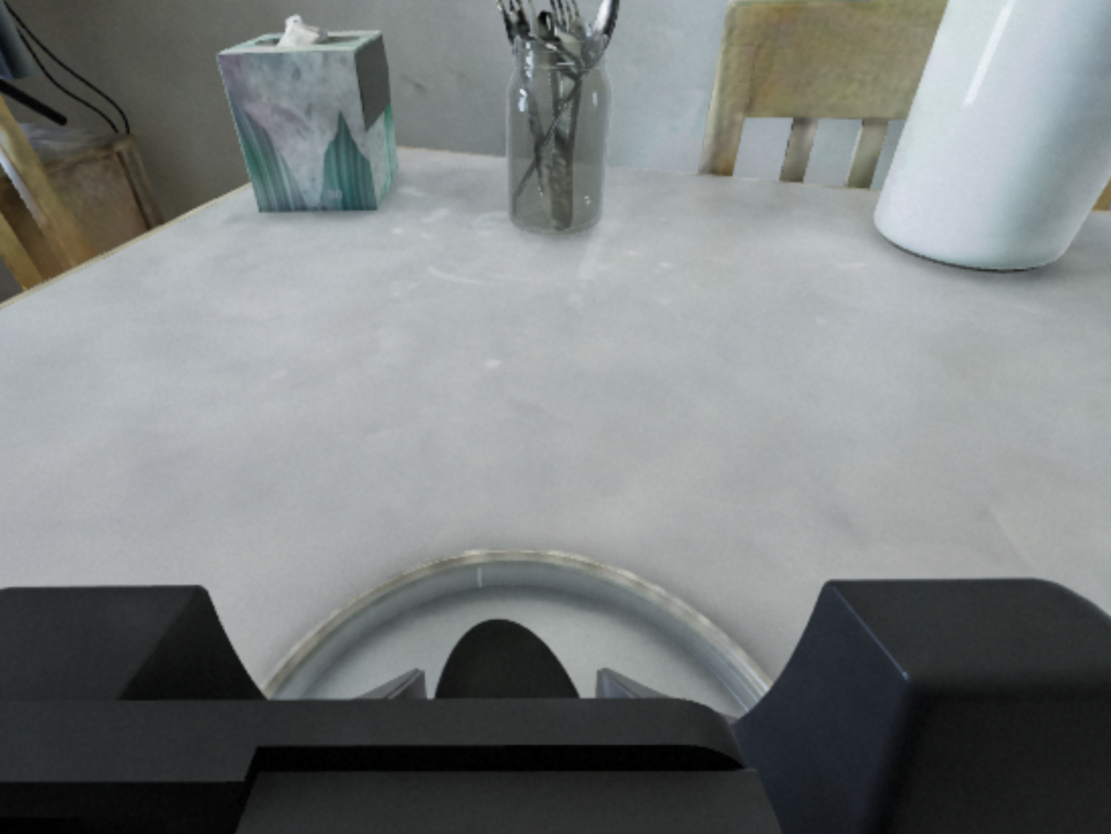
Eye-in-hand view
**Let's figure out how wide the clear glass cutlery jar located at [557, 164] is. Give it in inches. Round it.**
I'd estimate 3 in.

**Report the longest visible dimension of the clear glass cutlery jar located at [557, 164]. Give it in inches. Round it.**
I'd guess 5 in.

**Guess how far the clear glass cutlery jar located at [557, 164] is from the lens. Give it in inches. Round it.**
Around 17 in.

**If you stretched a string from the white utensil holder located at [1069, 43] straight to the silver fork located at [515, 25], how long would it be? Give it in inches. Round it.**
13 in

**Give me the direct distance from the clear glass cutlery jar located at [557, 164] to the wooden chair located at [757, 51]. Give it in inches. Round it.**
About 11 in apart.

